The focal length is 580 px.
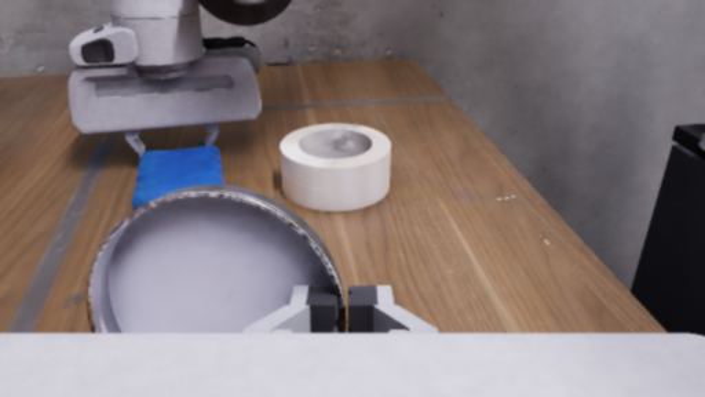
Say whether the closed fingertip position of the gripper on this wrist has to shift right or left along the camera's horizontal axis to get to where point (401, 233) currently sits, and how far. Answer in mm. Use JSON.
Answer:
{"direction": "right", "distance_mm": 49}

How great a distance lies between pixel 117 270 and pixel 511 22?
1.017m

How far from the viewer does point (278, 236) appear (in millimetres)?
194

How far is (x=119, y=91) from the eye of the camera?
0.614m

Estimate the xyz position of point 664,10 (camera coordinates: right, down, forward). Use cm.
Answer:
(59.4, -35.8, 111.0)

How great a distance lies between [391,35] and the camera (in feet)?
3.469

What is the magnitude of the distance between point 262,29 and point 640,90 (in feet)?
2.513

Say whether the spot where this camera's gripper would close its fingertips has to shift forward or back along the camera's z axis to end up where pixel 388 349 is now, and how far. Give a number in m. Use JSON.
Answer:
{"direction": "back", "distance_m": 0.062}

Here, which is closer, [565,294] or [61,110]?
[565,294]

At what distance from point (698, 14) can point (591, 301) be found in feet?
3.042

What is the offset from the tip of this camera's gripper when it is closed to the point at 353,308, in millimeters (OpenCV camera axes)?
(4, -2, -20)

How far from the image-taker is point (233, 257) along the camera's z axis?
197 millimetres

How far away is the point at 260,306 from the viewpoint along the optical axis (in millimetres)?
202

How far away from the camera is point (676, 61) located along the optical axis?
1165mm

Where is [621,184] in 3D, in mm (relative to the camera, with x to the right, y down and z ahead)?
(595, -32, 1288)

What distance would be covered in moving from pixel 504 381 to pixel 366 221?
0.442 meters

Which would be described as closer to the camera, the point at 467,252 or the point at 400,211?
the point at 467,252

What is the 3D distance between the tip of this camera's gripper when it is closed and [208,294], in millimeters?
47

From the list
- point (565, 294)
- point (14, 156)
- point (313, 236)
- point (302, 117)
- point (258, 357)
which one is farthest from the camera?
point (302, 117)

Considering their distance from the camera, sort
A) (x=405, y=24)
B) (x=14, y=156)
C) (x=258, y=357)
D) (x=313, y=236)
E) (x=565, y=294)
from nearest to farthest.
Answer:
(x=258, y=357) → (x=313, y=236) → (x=565, y=294) → (x=14, y=156) → (x=405, y=24)

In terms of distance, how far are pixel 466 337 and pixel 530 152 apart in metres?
1.133

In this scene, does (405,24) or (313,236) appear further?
(405,24)

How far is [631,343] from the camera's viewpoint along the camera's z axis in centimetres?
14.1

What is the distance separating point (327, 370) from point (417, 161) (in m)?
0.569

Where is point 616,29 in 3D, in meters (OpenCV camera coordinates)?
(0.505, -0.323, 1.115)

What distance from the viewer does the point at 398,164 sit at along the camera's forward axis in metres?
0.681

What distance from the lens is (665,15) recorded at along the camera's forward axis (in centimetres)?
111.6
